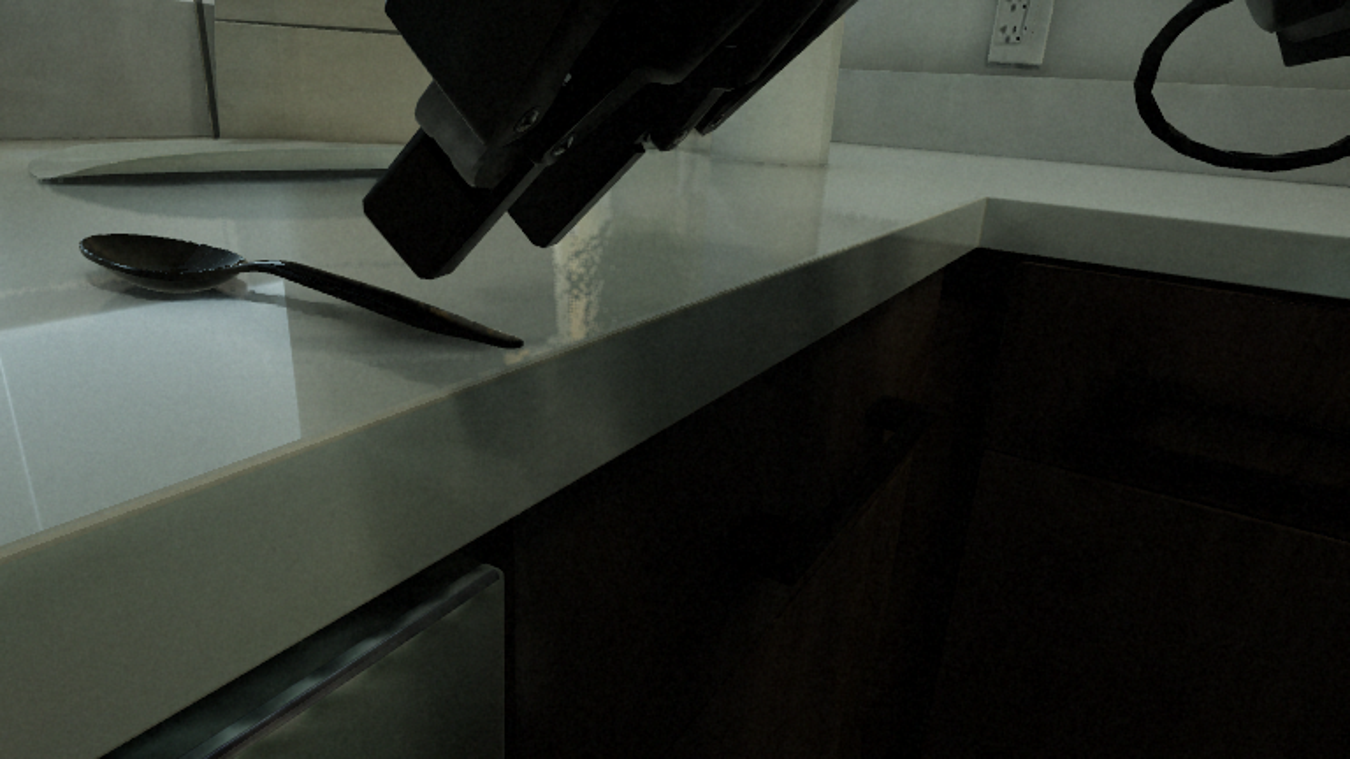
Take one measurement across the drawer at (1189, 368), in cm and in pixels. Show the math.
Actual span ≈ 14.9 cm
Opposite edges: (1165, 491), (1206, 288)
Span in the image = √((1206 − 1165)² + (491 − 288)²) = 207 px
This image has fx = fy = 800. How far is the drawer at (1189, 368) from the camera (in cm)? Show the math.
Depth = focal length × actual span ÷ span in the image = 800 × 14.9 ÷ 207 = 57.6 cm
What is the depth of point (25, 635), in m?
0.105
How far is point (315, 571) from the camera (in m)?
0.143
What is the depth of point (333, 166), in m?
0.469
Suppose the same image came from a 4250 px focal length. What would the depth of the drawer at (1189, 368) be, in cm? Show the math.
Depth = focal length × actual span ÷ span in the image = 4250 × 14.9 ÷ 207 = 305.9 cm
